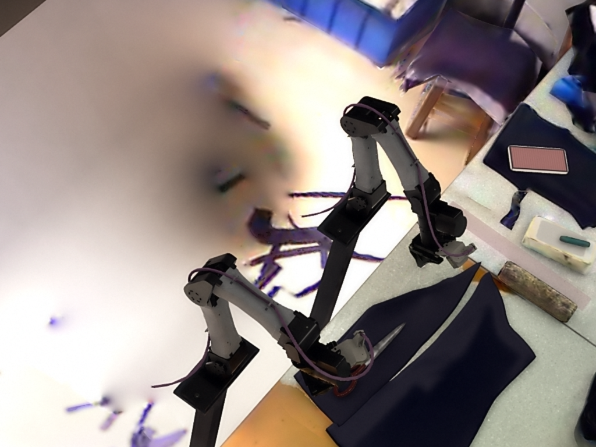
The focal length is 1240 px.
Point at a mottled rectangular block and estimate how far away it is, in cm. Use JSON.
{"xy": [535, 289], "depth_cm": 327.0}
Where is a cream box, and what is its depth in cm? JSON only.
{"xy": [576, 256], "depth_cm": 334.2}
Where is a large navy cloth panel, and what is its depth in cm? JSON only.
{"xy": [457, 362], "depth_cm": 315.0}
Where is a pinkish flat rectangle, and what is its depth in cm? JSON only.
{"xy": [520, 157], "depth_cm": 353.7}
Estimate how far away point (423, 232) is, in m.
3.162
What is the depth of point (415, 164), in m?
3.056
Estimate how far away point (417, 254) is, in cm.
322.4
